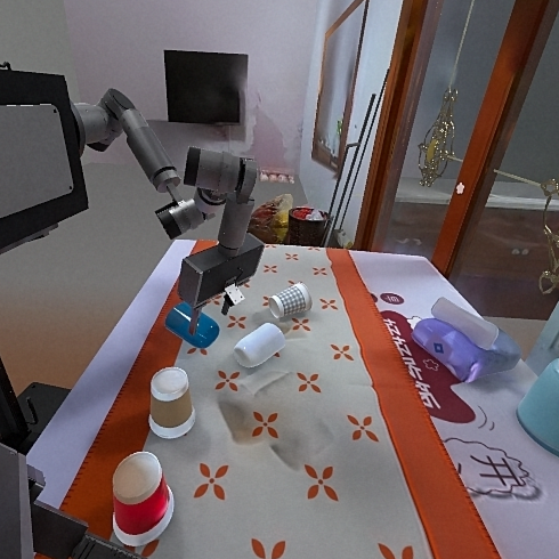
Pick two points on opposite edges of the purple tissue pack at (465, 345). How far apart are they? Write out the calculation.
Real size ~ 12.3 cm
Edge pixels: (446, 367), (487, 321)
Size in the image = sqrt((487 - 446)**2 + (367 - 321)**2) = 62 px
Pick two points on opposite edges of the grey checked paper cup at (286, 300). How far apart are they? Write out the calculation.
Real size ~ 10.4 cm
Edge pixels: (269, 305), (310, 294)
Size in the image = sqrt((310 - 269)**2 + (305 - 294)**2) = 42 px
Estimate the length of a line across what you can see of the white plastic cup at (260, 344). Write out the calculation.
Real size ~ 10.6 cm
Edge pixels: (237, 361), (281, 330)
Size in the image = sqrt((281 - 237)**2 + (361 - 330)**2) = 54 px
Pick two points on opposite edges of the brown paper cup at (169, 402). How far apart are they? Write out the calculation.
Real size ~ 6.1 cm
Edge pixels: (150, 402), (191, 402)
Size in the image = 191 - 150 = 41 px
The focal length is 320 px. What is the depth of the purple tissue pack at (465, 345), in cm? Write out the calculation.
Depth = focal length * real size / size in the image = 320 * 12.3 / 62 = 63.5 cm
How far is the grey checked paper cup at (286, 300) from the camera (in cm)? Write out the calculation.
Depth = focal length * real size / size in the image = 320 * 10.4 / 42 = 79.2 cm
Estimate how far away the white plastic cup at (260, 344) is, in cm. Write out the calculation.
Depth = focal length * real size / size in the image = 320 * 10.6 / 54 = 62.8 cm
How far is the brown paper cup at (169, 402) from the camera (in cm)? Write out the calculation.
Depth = focal length * real size / size in the image = 320 * 6.1 / 41 = 47.6 cm
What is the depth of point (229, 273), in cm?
55.6
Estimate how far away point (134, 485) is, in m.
0.372
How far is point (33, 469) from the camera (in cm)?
21.2
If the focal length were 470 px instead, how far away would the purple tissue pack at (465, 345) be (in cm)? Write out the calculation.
Depth = focal length * real size / size in the image = 470 * 12.3 / 62 = 93.2 cm
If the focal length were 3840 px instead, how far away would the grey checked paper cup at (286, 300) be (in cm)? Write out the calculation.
Depth = focal length * real size / size in the image = 3840 * 10.4 / 42 = 950.9 cm
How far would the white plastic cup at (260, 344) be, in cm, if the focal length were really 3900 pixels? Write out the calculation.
Depth = focal length * real size / size in the image = 3900 * 10.6 / 54 = 765.6 cm
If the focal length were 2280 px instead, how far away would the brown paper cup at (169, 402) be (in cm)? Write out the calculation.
Depth = focal length * real size / size in the image = 2280 * 6.1 / 41 = 339.2 cm
